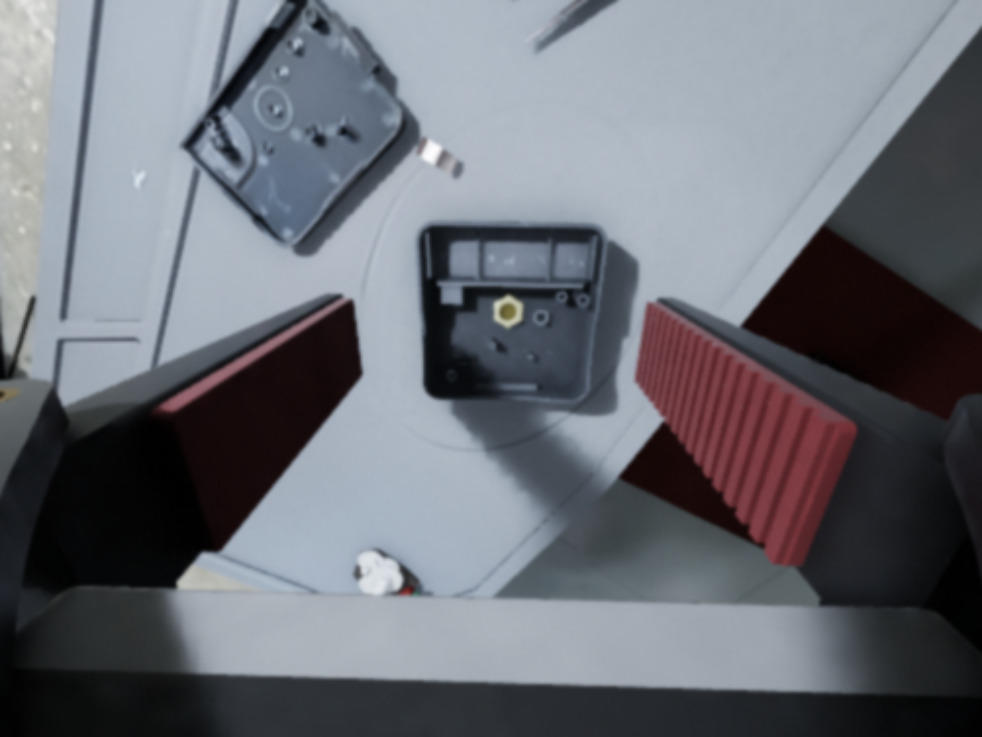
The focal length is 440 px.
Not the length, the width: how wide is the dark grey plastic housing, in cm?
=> 5.6 centimetres
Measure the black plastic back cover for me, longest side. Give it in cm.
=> 6.0 centimetres
